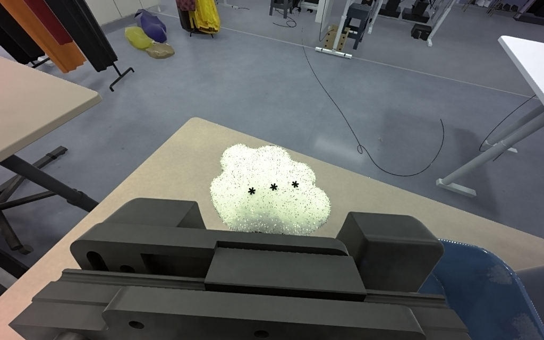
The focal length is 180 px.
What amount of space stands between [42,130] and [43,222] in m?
1.074

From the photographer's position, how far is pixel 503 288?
0.206m

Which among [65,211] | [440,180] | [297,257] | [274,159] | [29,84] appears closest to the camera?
[297,257]

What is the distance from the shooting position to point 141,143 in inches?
61.48

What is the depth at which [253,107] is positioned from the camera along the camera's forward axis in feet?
6.318

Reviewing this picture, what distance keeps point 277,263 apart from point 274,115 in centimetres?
192.2

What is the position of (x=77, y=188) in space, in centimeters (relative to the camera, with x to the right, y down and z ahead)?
(-136.4, 13.2, 129.6)

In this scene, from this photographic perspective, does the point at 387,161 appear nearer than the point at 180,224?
No

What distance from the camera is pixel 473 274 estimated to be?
0.766ft

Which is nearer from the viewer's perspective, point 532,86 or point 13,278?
point 13,278

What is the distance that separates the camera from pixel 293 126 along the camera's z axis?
5.895 feet

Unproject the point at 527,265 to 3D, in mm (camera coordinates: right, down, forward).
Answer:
(414, 155, 298)

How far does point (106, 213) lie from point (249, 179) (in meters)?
0.311

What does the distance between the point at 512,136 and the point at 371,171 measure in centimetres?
75.6

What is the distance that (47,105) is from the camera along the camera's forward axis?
0.586 meters

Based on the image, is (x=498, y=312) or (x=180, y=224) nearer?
(x=180, y=224)

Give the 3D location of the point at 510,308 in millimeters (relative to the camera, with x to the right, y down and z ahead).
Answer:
(256, 148, 197)

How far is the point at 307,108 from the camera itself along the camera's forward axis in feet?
6.455

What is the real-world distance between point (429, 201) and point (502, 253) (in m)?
0.122

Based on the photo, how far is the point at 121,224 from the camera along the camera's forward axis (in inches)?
1.65

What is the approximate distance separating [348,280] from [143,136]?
1970 mm

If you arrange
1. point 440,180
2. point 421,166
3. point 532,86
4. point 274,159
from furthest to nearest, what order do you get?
point 421,166 → point 440,180 → point 532,86 → point 274,159

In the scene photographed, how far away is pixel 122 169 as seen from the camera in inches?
55.34
